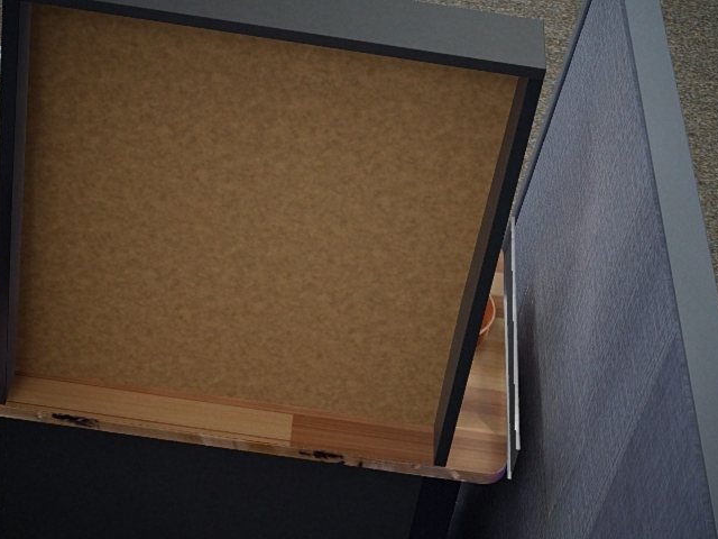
Input: does the camera sit more than 1 m from the point at x=325, y=512
Output: yes
Input: How far away from the viewer does the point at x=579, y=489 sit? No need to be exact.
Output: 1.3 m
Input: What depth would a depth sensor at the camera report for the point at x=310, y=131? No need to be exact.
Output: 1.3 m
Input: How far away from the viewer does the point at x=347, y=194 sit? No need to be exact.
Output: 1.3 m
Input: How far would I have to move to get from the point at x=633, y=217 to the point at x=325, y=512 in a straight line? No need to be exact.
Output: 0.3 m
Input: Is the point at x=150, y=111 less than 0.9 m out from the lens?
Output: no
Input: For this image, determine the depth of the point at x=81, y=81. No need to be exact.
Output: 1.2 m
